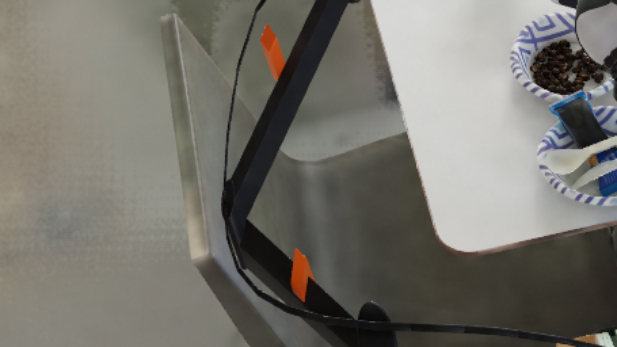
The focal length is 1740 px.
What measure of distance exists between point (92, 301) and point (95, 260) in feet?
0.281

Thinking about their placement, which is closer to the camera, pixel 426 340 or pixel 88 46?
pixel 426 340

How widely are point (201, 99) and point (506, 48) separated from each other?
0.405 meters

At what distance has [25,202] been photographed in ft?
10.472

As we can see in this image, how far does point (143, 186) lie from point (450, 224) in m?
1.153

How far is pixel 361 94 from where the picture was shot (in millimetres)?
3241

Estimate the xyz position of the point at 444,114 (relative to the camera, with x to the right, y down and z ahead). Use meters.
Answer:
(0.173, -0.075, 2.232)

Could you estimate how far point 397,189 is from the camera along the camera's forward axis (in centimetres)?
256.6

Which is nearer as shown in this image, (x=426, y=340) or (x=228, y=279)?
(x=228, y=279)

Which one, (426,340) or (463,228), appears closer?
(463,228)

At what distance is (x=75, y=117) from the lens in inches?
129.87

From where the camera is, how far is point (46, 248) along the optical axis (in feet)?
10.246

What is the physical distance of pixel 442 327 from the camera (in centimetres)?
156.5

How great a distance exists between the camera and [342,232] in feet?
8.347

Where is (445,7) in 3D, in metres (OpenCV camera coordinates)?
(0.184, -0.223, 2.341)

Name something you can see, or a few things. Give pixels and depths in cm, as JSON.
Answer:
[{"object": "plastic knife", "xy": [594, 171], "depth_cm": 211.9}, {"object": "snack packet", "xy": [585, 121], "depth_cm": 214.5}, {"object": "spoon", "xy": [568, 161], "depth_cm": 213.1}, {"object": "patterned paper bowl", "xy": [533, 37], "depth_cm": 225.8}]

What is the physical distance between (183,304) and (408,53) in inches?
34.72

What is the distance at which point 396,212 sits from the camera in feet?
8.344
